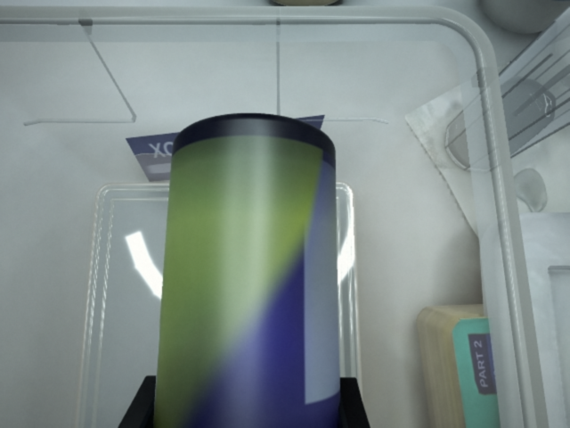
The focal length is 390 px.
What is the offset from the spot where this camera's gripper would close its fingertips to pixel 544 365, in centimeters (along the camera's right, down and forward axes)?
(11.8, 0.7, 4.3)

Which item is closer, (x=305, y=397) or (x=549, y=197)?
(x=305, y=397)

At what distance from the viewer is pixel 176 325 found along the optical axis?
0.305 ft

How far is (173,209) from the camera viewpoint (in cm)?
10.4

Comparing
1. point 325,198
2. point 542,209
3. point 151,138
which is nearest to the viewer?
point 325,198

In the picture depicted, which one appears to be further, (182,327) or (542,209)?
(542,209)

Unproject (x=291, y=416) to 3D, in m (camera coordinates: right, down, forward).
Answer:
(0.001, 0.045, 0.086)

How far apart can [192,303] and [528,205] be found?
21.7 cm

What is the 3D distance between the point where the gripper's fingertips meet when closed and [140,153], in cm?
13.3

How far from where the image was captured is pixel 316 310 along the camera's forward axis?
9.5cm

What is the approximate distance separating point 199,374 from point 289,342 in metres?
0.021

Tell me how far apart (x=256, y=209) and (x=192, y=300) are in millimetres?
26

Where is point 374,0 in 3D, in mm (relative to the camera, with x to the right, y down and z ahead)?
(60, -142, 257)

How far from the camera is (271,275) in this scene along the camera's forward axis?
0.091m

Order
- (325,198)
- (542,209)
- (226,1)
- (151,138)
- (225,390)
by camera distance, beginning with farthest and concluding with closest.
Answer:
1. (226,1)
2. (542,209)
3. (151,138)
4. (325,198)
5. (225,390)

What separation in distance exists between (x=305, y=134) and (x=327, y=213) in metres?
0.022

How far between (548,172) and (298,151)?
0.671ft

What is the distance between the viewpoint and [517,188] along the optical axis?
9.01 inches

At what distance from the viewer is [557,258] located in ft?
0.553

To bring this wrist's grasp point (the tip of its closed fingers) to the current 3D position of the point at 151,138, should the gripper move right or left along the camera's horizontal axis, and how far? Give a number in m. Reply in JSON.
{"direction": "left", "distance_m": 0.053}

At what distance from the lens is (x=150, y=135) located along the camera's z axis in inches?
7.09

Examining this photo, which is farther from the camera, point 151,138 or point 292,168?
point 151,138

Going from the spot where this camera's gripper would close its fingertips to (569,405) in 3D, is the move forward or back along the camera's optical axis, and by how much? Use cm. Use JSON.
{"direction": "forward", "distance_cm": 4.5}

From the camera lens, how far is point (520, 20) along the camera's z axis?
241mm

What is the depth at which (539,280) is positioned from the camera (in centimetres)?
16.7

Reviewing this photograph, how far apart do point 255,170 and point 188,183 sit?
0.060ft

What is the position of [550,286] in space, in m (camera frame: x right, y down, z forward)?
(0.118, 0.032, 0.171)
